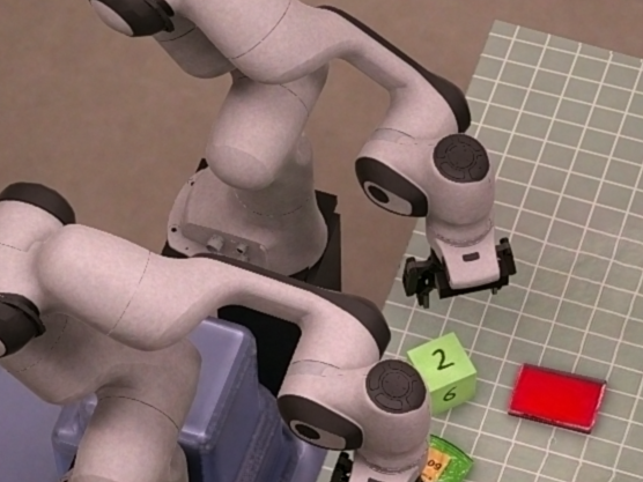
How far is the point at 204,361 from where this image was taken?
4438 millimetres

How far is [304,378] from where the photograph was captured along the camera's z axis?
3764 mm

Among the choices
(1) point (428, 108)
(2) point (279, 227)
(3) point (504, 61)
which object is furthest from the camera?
(3) point (504, 61)

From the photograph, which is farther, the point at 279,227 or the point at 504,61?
the point at 504,61

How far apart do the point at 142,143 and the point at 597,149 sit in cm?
112.9

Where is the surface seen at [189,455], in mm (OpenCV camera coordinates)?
(-179, 291, 4399)

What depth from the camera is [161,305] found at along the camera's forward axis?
3711mm

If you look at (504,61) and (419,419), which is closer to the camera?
(419,419)

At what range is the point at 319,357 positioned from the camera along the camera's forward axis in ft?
12.386

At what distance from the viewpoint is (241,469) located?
4.599 meters

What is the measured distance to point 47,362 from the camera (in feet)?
12.752

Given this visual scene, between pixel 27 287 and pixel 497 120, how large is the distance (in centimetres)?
113.3

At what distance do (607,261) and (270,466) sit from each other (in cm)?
58.0

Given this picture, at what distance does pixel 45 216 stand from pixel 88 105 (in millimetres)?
1796

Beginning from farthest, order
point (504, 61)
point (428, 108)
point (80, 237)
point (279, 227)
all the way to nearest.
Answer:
1. point (504, 61)
2. point (279, 227)
3. point (428, 108)
4. point (80, 237)

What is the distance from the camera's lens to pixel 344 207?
17.910 ft

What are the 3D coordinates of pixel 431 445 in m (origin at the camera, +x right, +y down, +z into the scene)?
(0.149, 0.276, 4.385)

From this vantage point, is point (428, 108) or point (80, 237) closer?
point (80, 237)

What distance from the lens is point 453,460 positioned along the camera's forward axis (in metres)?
4.367

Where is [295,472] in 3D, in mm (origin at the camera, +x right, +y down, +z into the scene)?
(-38, 340, 4774)

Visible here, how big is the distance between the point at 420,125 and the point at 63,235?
22.21 inches

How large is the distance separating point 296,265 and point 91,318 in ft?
2.715

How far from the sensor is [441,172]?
399.4cm
